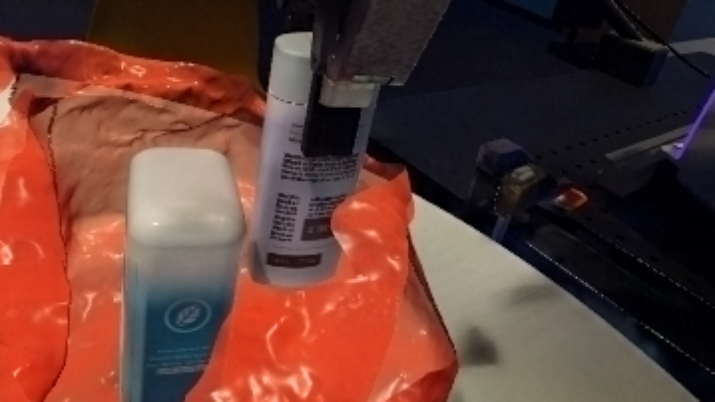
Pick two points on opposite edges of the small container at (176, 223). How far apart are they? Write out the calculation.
Actual span ≈ 3.9 cm
Edges: (121, 283), (236, 288)
Span in the image = √((236 − 121)² + (288 − 283)²) = 115 px
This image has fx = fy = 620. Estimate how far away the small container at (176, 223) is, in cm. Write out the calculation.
Depth = focal length × actual span ÷ span in the image = 620 × 3.9 ÷ 115 = 21.0 cm
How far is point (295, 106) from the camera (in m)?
0.249
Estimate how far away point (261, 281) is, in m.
0.288
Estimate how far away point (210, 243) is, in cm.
20.5
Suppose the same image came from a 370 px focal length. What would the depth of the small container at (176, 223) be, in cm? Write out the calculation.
Depth = focal length × actual span ÷ span in the image = 370 × 3.9 ÷ 115 = 12.5 cm
